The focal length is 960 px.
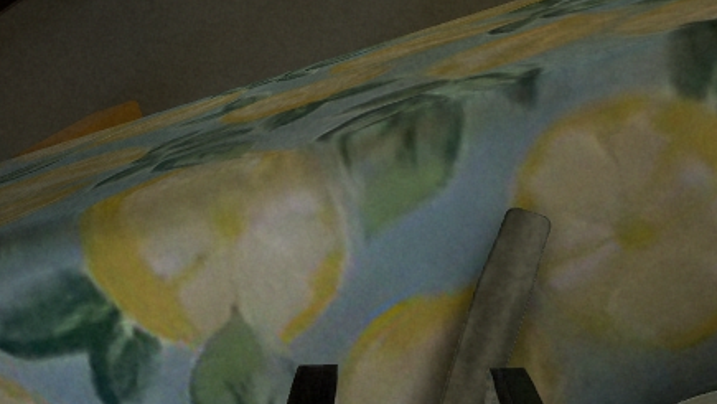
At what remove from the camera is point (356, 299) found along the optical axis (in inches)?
11.23

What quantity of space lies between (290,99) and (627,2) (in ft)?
0.474

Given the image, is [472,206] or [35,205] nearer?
[472,206]

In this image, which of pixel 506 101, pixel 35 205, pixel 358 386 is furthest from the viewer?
pixel 35 205

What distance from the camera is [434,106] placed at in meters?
0.280

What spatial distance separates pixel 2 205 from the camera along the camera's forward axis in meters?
0.370

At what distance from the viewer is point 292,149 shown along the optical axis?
0.283 m

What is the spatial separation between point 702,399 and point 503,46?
15.5 centimetres

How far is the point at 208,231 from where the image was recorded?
28.1 cm

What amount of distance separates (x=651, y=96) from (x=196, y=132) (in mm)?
202

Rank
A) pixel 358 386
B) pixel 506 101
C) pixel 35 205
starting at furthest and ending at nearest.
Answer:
pixel 35 205 → pixel 358 386 → pixel 506 101

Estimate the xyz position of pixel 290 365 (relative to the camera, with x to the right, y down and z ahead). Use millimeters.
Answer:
(-20, 49, 290)

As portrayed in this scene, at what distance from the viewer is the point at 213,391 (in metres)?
0.293

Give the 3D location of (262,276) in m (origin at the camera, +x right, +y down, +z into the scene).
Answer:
(-0.028, 0.022, 0.284)

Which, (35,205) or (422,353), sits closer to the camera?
(422,353)

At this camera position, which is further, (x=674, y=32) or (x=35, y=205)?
(x=35, y=205)

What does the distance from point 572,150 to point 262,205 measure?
90mm

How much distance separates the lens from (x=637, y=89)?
26.8cm

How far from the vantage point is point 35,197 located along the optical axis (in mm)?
361

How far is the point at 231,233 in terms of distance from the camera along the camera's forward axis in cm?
28.1

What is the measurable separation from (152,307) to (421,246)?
0.267 ft

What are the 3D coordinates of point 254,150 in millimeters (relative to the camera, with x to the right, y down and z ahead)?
(-32, -16, 302)

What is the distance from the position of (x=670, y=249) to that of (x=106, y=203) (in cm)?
16.6
